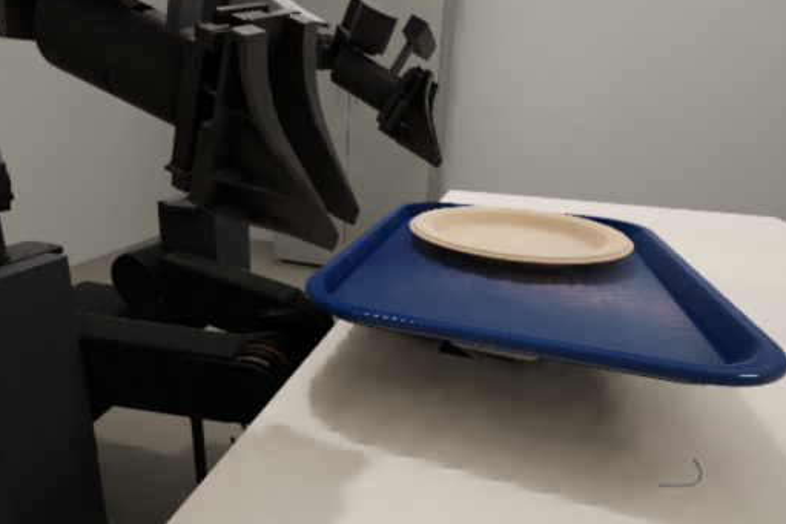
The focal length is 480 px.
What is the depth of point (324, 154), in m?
0.29
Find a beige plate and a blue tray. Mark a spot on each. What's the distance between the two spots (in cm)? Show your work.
Beige plate: pixel (533, 229), depth ~ 58.8 cm
Blue tray: pixel (625, 328), depth ~ 34.0 cm
Offset in the image plane ~ 9.2 cm
Depth offset = 58.8 - 34.0 = 24.8 cm
Distance = sqrt(offset in the image plane**2 + depth offset**2) = sqrt(9.2**2 + 24.8**2) = 26.5 cm
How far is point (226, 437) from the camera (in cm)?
142.8
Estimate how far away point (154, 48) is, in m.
0.26
